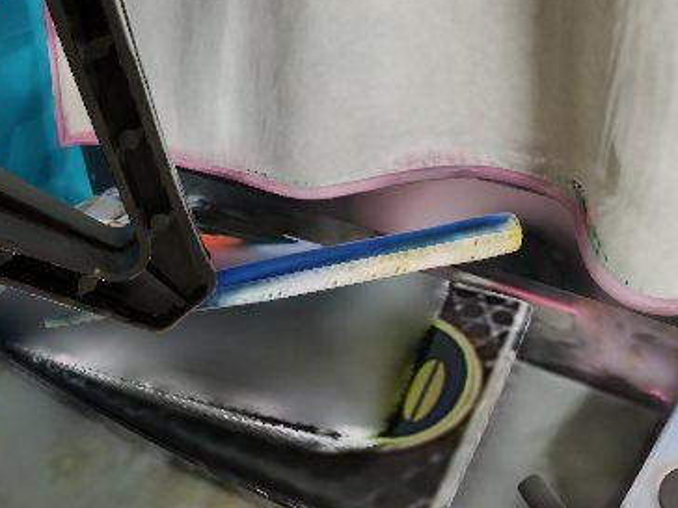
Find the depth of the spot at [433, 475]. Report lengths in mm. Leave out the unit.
125
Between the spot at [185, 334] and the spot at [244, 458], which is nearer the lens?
spot at [244, 458]
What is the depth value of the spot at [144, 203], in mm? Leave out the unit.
86
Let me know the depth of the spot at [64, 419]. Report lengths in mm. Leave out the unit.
155
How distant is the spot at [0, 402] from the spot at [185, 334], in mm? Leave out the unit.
65
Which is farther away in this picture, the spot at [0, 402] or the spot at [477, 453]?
spot at [0, 402]
